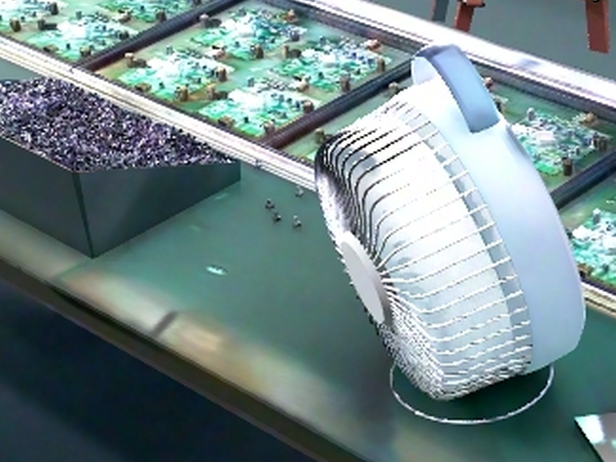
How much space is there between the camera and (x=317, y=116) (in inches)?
72.61

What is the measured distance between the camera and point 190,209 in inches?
67.76

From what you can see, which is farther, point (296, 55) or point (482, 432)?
point (296, 55)

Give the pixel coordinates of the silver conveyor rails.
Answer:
[575, 80]

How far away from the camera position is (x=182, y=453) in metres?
2.611

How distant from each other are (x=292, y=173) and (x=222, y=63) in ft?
0.973

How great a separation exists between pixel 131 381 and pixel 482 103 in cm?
159.4

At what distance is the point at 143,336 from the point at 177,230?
17.5 centimetres

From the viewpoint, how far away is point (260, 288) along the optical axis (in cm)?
158.4

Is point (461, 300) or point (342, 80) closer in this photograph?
point (461, 300)

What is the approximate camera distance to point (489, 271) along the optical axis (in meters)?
1.276

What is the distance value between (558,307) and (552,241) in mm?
54

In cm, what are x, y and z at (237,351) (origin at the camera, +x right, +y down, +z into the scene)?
(-6.0, 10.3, 150.3)

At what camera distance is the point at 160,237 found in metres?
1.681

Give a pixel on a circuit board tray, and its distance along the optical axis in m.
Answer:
[90, 19], 2.151 m

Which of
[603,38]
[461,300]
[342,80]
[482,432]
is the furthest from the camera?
[342,80]

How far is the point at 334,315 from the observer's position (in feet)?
5.030

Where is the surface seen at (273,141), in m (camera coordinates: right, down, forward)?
(-0.035, -0.093, 1.809)

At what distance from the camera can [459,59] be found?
1291 millimetres
